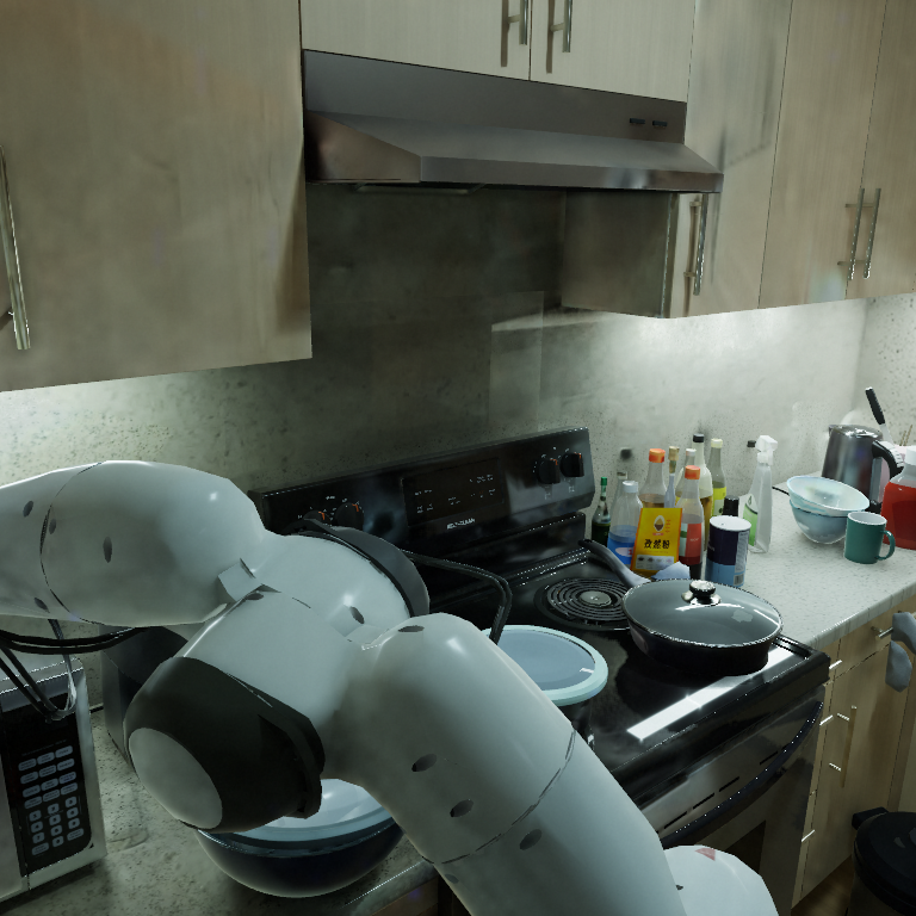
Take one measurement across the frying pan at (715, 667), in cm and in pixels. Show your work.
Real size ≈ 20.2 cm
Opposite edges: (635, 643), (761, 660)
Apparent size = √((761 - 635)² + (660 - 643)²) = 127 px
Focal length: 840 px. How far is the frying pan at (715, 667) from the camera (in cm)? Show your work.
Depth = focal length × real size / apparent size = 840 × 20.2 / 127 = 133.6 cm
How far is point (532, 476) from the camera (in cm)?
170.5
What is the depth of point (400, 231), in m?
1.528
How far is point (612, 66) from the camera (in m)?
1.364
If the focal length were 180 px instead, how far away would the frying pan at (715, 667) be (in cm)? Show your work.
Depth = focal length × real size / apparent size = 180 × 20.2 / 127 = 28.6 cm
